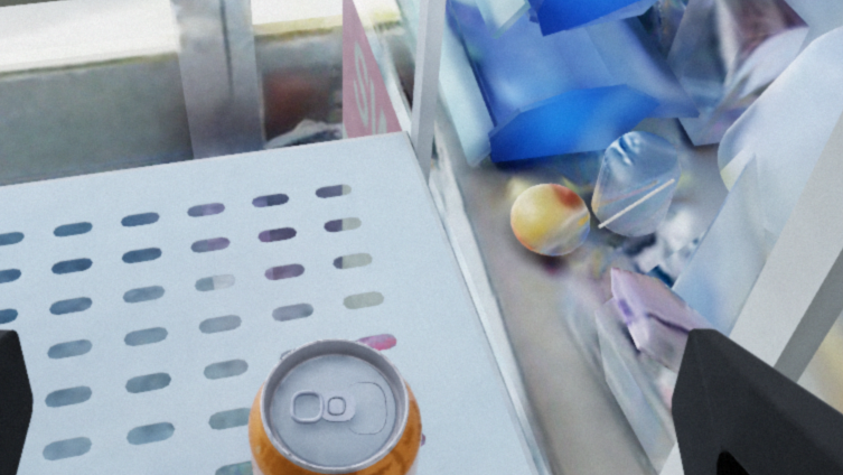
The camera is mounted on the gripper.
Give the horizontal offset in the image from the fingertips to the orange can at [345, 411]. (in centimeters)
left by 0.5 cm
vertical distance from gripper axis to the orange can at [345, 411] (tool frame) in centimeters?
down by 16.1 cm
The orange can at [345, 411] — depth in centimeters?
31.9 cm
